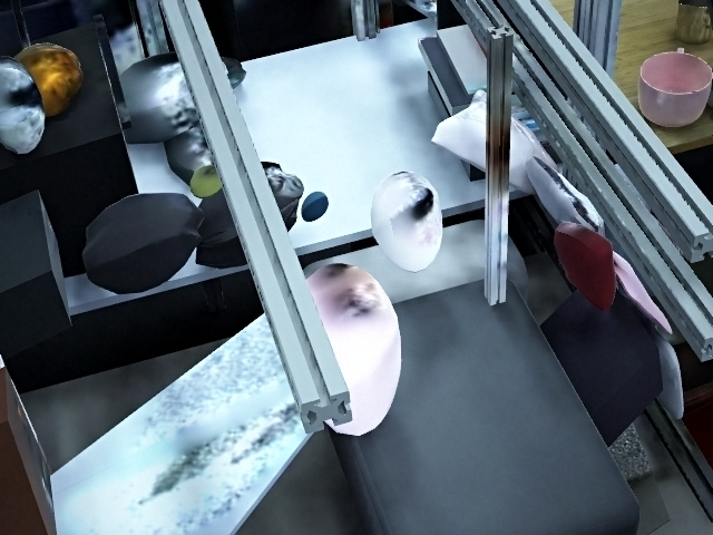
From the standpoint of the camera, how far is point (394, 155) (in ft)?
7.194

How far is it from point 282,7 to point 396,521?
185.2 cm

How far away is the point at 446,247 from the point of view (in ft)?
6.455

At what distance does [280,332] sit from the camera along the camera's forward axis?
3.369ft

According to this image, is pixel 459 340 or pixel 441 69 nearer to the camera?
pixel 459 340

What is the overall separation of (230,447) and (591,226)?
24.57 inches

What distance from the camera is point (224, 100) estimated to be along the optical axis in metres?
1.267

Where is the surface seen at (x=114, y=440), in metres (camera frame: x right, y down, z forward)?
(-0.342, 0.245, 1.653)

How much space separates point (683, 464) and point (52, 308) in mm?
1017

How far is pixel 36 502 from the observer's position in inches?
53.21

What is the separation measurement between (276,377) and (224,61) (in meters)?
0.868

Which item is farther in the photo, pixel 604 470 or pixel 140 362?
pixel 140 362

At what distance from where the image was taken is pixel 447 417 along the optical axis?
1671 millimetres

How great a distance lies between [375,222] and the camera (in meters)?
1.708

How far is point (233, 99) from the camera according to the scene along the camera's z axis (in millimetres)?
1268

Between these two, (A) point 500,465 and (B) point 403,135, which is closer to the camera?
(A) point 500,465

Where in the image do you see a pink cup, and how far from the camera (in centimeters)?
(679, 79), 215.7 centimeters

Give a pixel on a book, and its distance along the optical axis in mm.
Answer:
(457, 98), 2074 mm

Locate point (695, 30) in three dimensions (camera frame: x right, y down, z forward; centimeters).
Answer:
(65.5, -45.7, 226.0)
